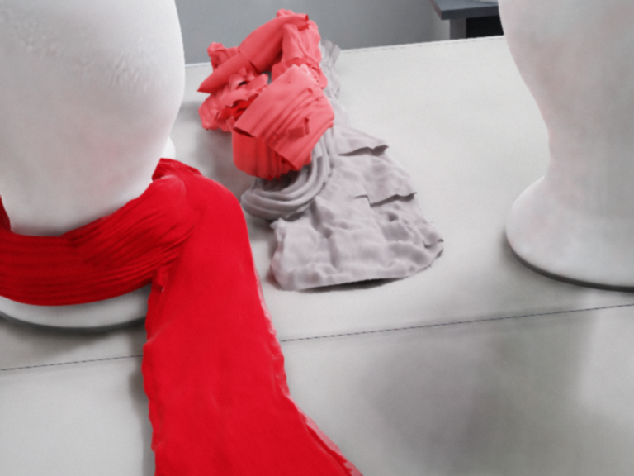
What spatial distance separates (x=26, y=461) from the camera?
0.610 meters

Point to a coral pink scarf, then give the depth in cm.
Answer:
[258,114], 83.6 cm

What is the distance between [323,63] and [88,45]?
0.499 meters

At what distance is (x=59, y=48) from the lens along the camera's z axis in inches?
24.23

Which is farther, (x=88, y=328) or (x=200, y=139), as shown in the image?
(x=200, y=139)

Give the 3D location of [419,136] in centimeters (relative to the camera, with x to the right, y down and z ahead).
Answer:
(9.3, -9.2, 99.7)

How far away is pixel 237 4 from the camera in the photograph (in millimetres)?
2833

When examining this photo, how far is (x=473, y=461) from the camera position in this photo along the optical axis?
0.582 metres

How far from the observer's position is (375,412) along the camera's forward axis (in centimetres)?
62.8

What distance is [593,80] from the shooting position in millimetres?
648

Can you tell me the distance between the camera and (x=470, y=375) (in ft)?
2.151

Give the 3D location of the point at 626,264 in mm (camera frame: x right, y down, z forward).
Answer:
(204, 17, 725)

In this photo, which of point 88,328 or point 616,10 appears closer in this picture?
point 616,10

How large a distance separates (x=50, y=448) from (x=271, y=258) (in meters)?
0.245

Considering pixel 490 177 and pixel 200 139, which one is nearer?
pixel 490 177

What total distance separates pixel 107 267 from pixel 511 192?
34.0 centimetres

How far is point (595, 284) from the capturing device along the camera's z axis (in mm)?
735

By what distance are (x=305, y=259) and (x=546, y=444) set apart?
257 mm
